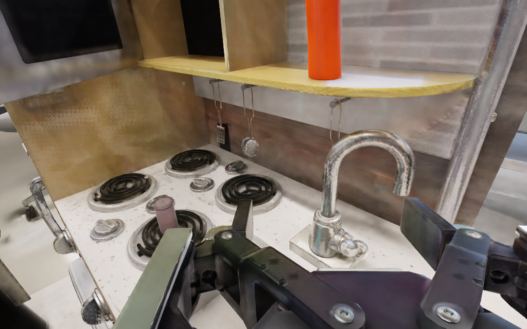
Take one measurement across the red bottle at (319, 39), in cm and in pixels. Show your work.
True span ≈ 3.4 cm
Opposite edges: (307, 40), (341, 39)
Span in pixels = √((341 - 307)² + (40 - 39)²) = 34 px
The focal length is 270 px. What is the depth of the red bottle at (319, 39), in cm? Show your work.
Depth = focal length × true span / span in pixels = 270 × 3.4 / 34 = 27.0 cm
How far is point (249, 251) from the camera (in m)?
0.099
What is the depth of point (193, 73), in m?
0.418
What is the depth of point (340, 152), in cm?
30.1
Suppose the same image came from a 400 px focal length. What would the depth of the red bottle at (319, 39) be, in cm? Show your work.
Depth = focal length × true span / span in pixels = 400 × 3.4 / 34 = 40.0 cm
